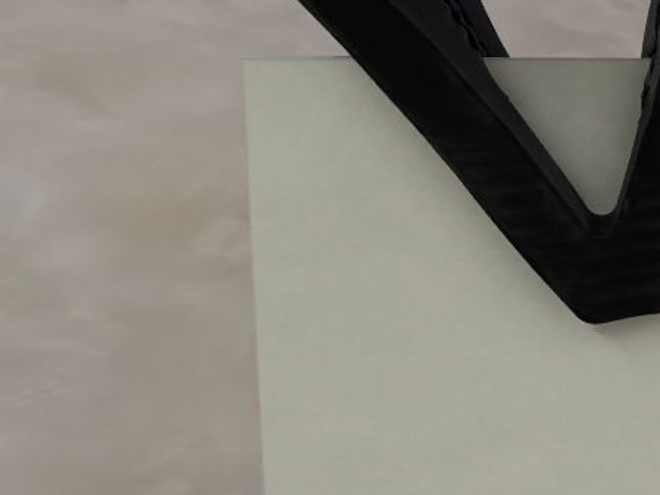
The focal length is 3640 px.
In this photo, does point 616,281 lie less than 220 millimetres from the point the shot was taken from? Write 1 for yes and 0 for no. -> 0
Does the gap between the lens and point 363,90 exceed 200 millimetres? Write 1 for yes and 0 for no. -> 1
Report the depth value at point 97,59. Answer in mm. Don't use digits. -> eight hundred six millimetres
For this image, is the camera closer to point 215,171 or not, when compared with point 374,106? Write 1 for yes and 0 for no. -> 0
